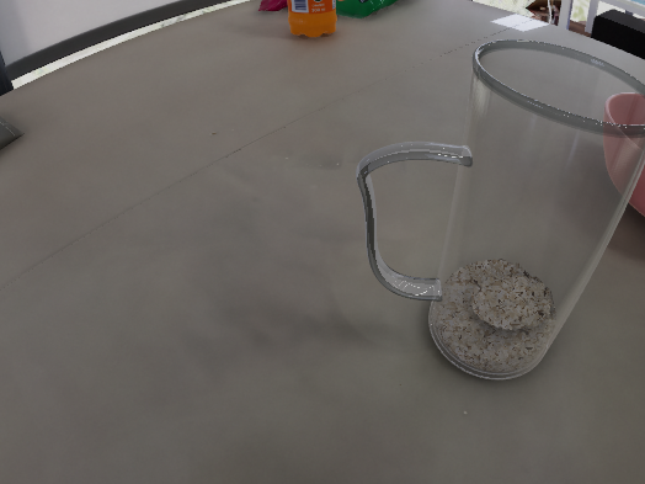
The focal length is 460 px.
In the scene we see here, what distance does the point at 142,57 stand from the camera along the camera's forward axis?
1.674 ft

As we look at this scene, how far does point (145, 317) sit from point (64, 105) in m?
0.333

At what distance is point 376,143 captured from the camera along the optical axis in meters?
0.331

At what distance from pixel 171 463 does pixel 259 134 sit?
9.89 inches

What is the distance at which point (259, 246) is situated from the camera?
0.832 feet

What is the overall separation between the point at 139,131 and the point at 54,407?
25.4 centimetres

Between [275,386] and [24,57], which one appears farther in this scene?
[24,57]

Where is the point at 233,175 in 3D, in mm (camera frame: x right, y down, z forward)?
(-60, -45, 306)

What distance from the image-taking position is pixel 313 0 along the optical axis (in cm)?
48.0

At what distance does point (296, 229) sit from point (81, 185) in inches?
6.77

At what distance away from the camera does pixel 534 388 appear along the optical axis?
18.4cm

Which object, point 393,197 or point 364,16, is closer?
point 393,197

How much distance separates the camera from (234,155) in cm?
32.4

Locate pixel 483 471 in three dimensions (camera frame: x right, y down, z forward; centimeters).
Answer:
(6.5, 8.9, 15.8)

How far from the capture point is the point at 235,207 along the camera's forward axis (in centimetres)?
28.0

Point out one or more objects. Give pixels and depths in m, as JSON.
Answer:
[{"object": "glass mug", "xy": [492, 317], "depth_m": 0.161}]

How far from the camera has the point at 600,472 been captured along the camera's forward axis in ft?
0.498

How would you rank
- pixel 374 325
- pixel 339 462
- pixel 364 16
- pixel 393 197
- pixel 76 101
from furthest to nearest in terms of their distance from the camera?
1. pixel 364 16
2. pixel 76 101
3. pixel 393 197
4. pixel 374 325
5. pixel 339 462
